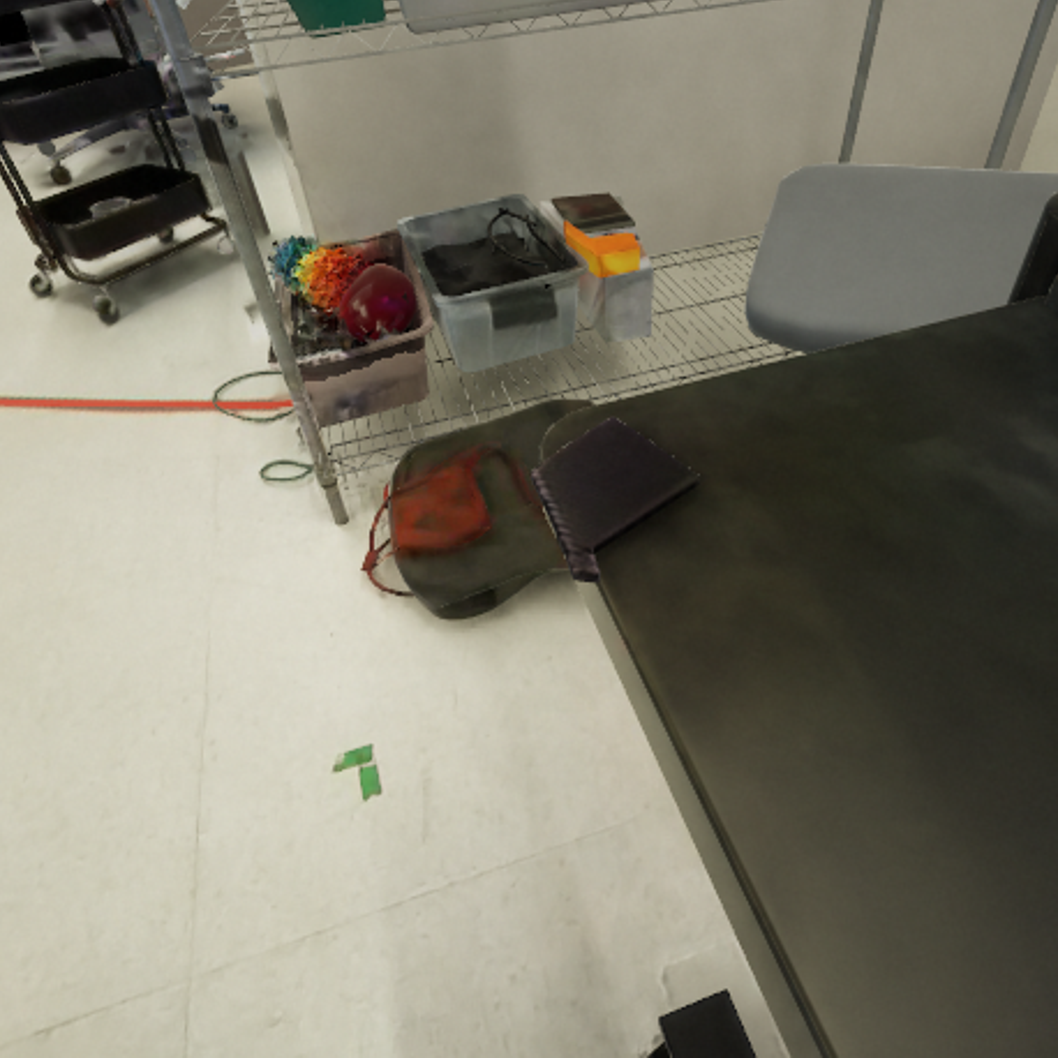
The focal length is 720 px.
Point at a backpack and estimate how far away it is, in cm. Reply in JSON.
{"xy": [467, 488], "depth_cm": 107.7}
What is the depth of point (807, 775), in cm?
10.1
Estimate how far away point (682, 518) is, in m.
0.14
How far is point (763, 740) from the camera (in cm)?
10.5
